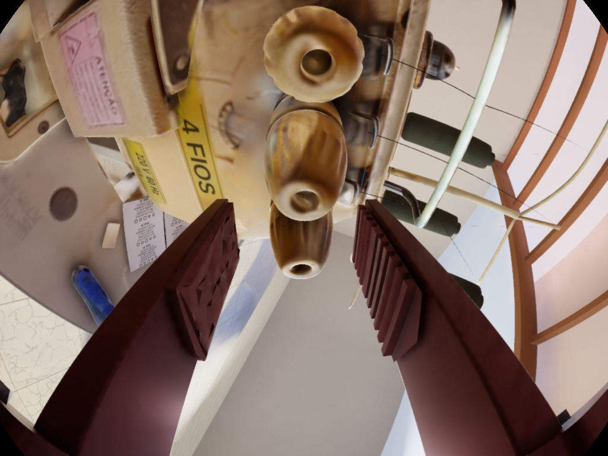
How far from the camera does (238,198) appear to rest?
13.4 cm

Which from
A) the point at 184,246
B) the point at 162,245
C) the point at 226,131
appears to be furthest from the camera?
the point at 162,245

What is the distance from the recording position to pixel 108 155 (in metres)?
0.473

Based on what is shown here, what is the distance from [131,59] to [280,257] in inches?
3.99

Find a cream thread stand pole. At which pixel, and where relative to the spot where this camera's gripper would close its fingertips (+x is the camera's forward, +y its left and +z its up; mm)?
(503, 209), offset (293, -391, 38)

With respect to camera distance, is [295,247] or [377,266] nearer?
[377,266]

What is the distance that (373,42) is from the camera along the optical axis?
61 mm

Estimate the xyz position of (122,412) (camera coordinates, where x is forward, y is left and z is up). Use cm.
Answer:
(1.9, 2.3, -2.3)

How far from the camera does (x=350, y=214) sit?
0.408 feet

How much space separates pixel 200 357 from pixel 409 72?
0.111m

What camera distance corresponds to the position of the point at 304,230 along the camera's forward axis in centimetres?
8.1

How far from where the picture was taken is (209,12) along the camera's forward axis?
0.061 m

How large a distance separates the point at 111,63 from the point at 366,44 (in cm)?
10.4

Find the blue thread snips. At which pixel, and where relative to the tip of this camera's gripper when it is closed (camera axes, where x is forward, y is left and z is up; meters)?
[100, 301], offset (0.087, 0.184, -0.066)

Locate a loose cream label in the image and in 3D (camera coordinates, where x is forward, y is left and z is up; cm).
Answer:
(110, 237), at (17.7, 17.5, -0.8)

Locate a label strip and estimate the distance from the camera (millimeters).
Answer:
(142, 217), 209 millimeters

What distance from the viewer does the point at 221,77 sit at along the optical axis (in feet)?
0.267

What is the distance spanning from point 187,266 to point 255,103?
0.073m

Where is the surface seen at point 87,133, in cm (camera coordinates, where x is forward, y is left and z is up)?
(10.4, 13.4, 5.8)

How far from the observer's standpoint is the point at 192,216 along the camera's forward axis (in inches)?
6.72
